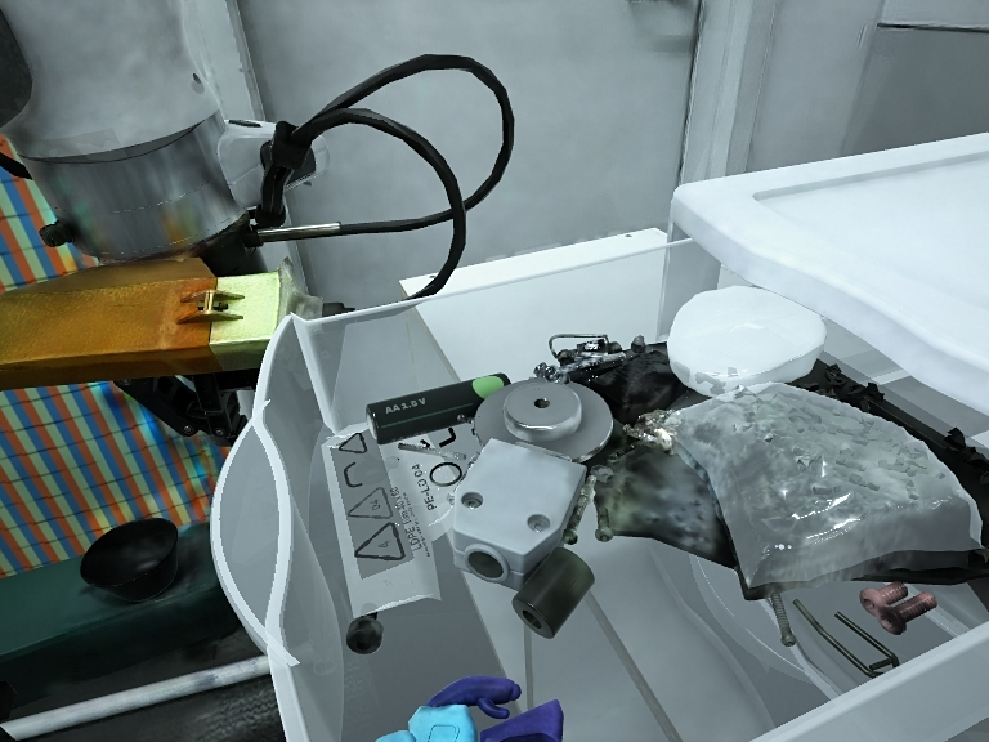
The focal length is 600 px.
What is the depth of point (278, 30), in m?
0.998
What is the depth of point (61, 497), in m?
1.051
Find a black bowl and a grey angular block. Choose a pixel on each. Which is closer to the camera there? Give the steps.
Black bowl: at (113, 570), depth ≈ 103.7 cm
Grey angular block: at (537, 501), depth ≈ 14.9 cm
Comparison: 14.9 < 103.7
Closer: grey angular block
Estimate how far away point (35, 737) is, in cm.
100.9
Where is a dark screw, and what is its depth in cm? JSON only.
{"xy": [361, 637], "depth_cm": 13.5}
